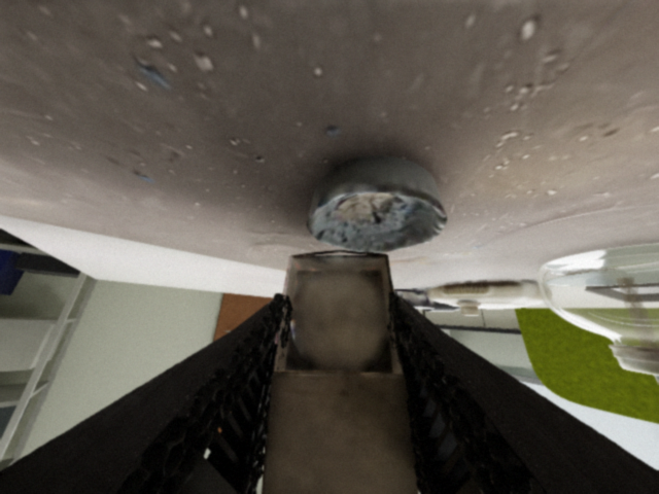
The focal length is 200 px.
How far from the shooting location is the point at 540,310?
931 millimetres

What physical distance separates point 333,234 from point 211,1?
0.232 ft

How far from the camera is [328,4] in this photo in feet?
0.099

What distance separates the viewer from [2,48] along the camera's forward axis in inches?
1.48

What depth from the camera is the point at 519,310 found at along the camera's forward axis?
0.987m

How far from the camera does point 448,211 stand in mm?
84

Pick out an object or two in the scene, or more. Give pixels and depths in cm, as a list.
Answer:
- grey disc (361,210): 8.4 cm

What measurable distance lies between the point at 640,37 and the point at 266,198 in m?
0.092

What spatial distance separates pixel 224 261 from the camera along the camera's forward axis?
19.8cm

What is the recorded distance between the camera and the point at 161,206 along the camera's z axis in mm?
92

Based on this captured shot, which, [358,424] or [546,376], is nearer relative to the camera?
[358,424]

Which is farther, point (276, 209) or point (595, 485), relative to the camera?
point (276, 209)

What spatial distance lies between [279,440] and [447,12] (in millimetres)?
120

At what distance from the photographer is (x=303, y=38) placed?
0.111 ft

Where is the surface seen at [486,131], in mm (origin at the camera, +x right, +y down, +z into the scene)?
(39, -28, 49)

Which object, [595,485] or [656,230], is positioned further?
[656,230]

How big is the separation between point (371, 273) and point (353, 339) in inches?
1.46

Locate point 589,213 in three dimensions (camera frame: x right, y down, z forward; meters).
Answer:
(0.106, -0.014, 0.080)
